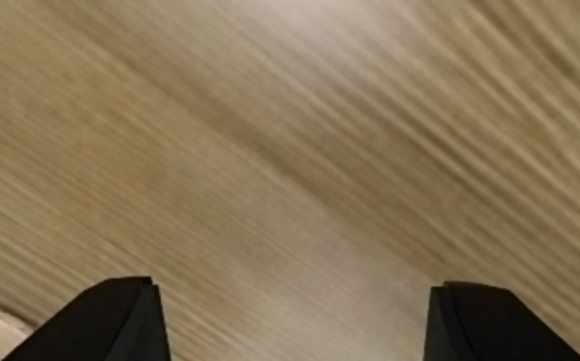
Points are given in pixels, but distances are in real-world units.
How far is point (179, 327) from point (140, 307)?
0.11 meters

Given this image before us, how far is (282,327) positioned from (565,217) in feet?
0.30

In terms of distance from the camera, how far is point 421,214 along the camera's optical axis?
0.17 m

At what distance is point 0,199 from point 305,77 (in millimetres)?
94

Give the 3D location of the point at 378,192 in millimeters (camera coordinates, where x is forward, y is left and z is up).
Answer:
(169, -26, -4)

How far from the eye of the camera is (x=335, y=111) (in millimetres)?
161

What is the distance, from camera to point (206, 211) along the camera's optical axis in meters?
0.17

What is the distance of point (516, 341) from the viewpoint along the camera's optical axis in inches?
2.87

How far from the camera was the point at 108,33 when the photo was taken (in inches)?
6.13

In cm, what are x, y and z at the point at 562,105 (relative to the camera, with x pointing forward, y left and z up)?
(15.9, -7.4, 2.0)

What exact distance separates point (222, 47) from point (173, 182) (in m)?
0.04

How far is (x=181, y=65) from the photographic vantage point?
0.16 meters

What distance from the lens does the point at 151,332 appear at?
8.3 centimetres

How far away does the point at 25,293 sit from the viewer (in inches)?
7.24

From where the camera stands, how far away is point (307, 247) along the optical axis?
17.6 centimetres

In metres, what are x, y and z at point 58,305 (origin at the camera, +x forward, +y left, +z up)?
(0.185, 0.073, -0.040)

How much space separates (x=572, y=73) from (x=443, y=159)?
4.0 centimetres
